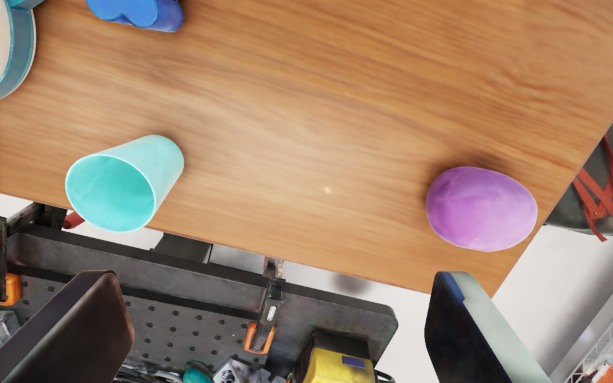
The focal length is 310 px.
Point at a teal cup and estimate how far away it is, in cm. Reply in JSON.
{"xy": [114, 203], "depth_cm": 20.2}
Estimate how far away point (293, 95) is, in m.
0.221
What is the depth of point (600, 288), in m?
1.264
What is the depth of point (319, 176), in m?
0.246
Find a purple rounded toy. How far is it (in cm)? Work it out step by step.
Location: (471, 200)
Edges: (474, 249), (488, 170)
Span in the image = √((488 − 474)² + (249 − 170)²) = 80 px
Real span ≈ 5.7 cm
Depth = focal length × real span / span in the image = 310 × 5.7 / 80 = 22.1 cm
